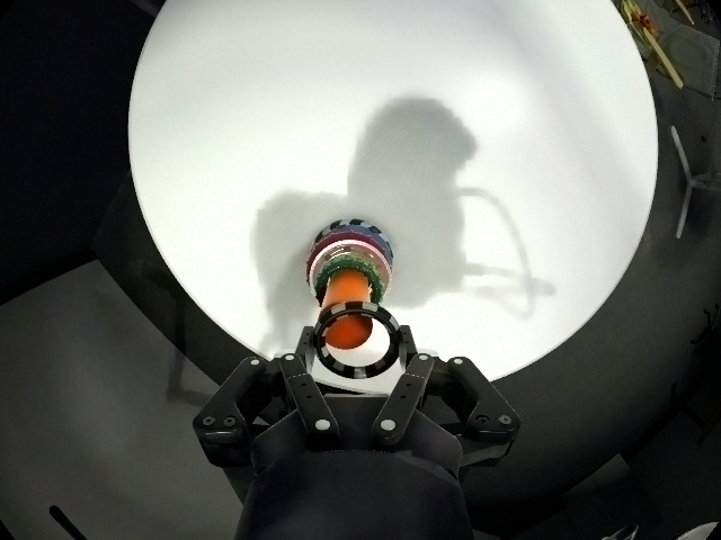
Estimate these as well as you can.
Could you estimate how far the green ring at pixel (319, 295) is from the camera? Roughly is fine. 28 cm
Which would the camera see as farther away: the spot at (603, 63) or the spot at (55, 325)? The spot at (55, 325)
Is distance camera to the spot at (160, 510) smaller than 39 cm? No
